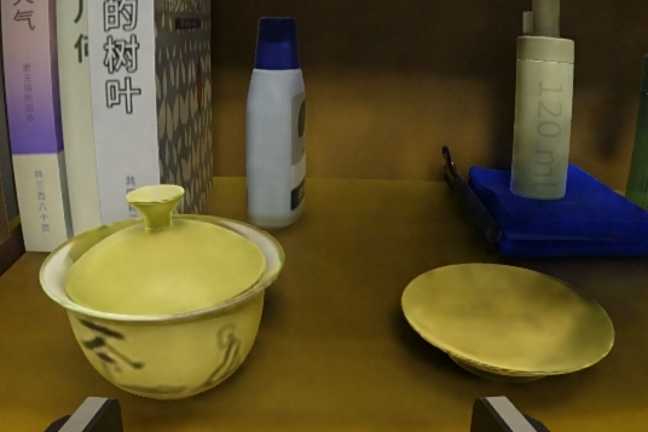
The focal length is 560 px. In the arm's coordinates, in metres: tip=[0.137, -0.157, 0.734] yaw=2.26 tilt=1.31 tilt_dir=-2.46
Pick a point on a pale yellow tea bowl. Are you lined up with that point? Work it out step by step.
Pale yellow tea bowl: at (226, 339)
Where the gripper would land if lowered vertically: below the image
Gap right in the image ~ -0.023 m
Gap up in the image ~ 0.049 m
Image right, in the arm's axes = (cos(yaw), sin(yaw)) = (cos(2.26), sin(2.26)) = (-0.636, 0.772)
Image up, in the arm's axes = (-sin(yaw), cos(yaw)) = (-0.772, -0.636)
Move = gap right * image right + gap up * image up = -0.023 * (-0.636, 0.772) + 0.049 * (-0.772, -0.636) = (-0.023, -0.049) m
Target = tip + move = (0.137, -0.157) + (-0.023, -0.049) = (0.114, -0.206) m
Length of the move = sqrt((-0.023)**2 + (-0.049)**2) = 0.054 m
Lined up (within 0.02 m)? 0.054 >= 0.02, so no
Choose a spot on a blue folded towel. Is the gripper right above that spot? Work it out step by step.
Blue folded towel: at (561, 231)
Where the gripper would land if lowered vertically: below the image
Gap right in the image ~ 0.166 m
Gap up in the image ~ 0.191 m
Image right, in the arm's axes = (cos(yaw), sin(yaw)) = (cos(2.26), sin(2.26)) = (-0.636, 0.772)
Image up, in the arm's axes = (-sin(yaw), cos(yaw)) = (-0.772, -0.636)
Move = gap right * image right + gap up * image up = 0.166 * (-0.636, 0.772) + 0.191 * (-0.772, -0.636) = (-0.253, 0.007) m
Target = tip + move = (0.137, -0.157) + (-0.253, 0.007) = (-0.116, -0.150) m
Length of the move = sqrt((-0.253)**2 + 0.007**2) = 0.253 m
Lined up (within 0.02 m)? 0.253 >= 0.02, so no
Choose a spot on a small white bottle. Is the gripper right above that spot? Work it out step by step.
Small white bottle: at (285, 200)
Where the gripper would land if lowered vertically: below the image
Gap right in the image ~ -0.006 m
Gap up in the image ~ 0.235 m
Image right, in the arm's axes = (cos(yaw), sin(yaw)) = (cos(2.26), sin(2.26)) = (-0.636, 0.772)
Image up, in the arm's axes = (-sin(yaw), cos(yaw)) = (-0.772, -0.636)
Move = gap right * image right + gap up * image up = -0.006 * (-0.636, 0.772) + 0.235 * (-0.772, -0.636) = (-0.178, -0.154) m
Target = tip + move = (0.137, -0.157) + (-0.178, -0.154) = (-0.041, -0.311) m
Length of the move = sqrt((-0.178)**2 + (-0.154)**2) = 0.235 m
Lined up (within 0.02 m)? 0.235 >= 0.02, so no
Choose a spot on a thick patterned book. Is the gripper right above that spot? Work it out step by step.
Thick patterned book: at (163, 19)
Where the gripper would land if lowered vertically: below the image
Gap right in the image ~ -0.067 m
Gap up in the image ~ 0.180 m
Image right, in the arm's axes = (cos(yaw), sin(yaw)) = (cos(2.26), sin(2.26)) = (-0.636, 0.772)
Image up, in the arm's axes = (-sin(yaw), cos(yaw)) = (-0.772, -0.636)
Move = gap right * image right + gap up * image up = -0.067 * (-0.636, 0.772) + 0.180 * (-0.772, -0.636) = (-0.096, -0.166) m
Target = tip + move = (0.137, -0.157) + (-0.096, -0.166) = (0.041, -0.323) m
Length of the move = sqrt((-0.096)**2 + (-0.166)**2) = 0.192 m
Lined up (within 0.02 m)? 0.192 >= 0.02, so no
